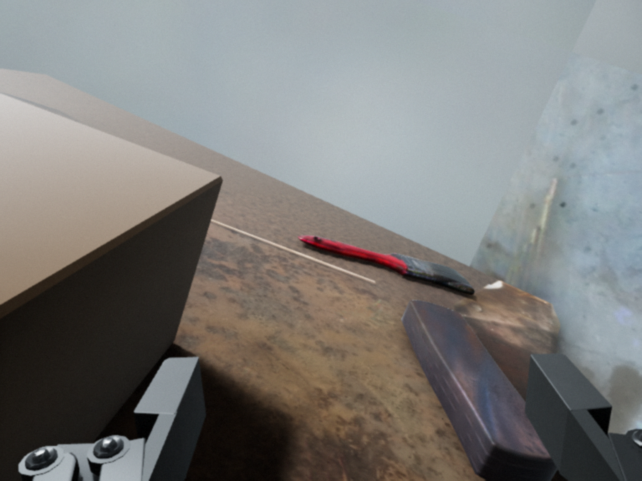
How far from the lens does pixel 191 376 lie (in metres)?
0.107

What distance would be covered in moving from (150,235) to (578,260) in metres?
0.701

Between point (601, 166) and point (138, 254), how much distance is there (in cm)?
69.5

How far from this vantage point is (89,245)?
6.82 inches

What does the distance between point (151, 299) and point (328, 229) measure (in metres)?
0.462

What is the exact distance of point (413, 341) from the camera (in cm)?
46.2

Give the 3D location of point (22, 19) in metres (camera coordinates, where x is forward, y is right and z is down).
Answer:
(1.040, -0.584, -0.432)

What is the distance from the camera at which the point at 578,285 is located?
30.36 inches

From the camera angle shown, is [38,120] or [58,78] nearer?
[38,120]

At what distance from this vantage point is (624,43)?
692mm

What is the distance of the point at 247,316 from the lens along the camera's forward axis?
1.344 ft

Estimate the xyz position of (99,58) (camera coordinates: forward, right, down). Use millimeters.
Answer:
(989, -411, -338)

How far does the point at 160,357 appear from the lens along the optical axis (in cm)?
32.5

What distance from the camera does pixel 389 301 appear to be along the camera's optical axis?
0.542 meters

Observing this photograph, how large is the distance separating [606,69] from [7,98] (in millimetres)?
702

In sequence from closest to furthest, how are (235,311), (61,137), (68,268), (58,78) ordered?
(68,268), (61,137), (235,311), (58,78)

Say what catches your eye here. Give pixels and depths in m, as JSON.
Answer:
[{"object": "red handled paint brush", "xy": [434, 271], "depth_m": 0.644}]

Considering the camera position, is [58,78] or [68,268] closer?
[68,268]
